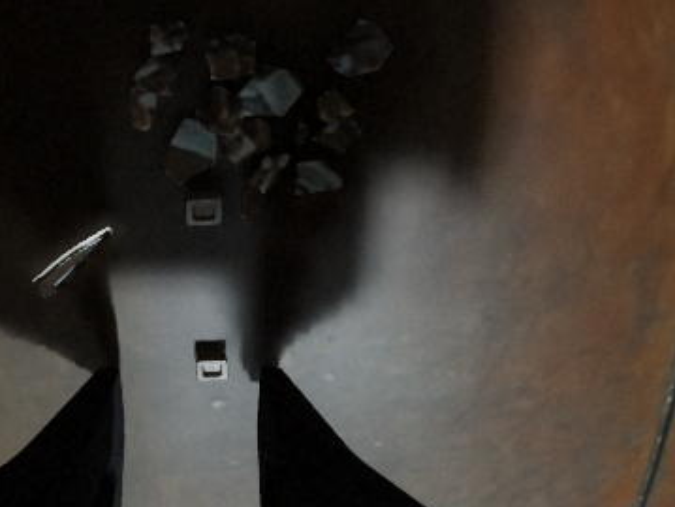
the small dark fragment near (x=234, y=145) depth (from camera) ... 0.10 metres
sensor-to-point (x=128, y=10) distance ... 0.09 metres
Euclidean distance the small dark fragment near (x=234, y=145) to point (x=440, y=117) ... 0.03 metres
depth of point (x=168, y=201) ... 0.10 metres
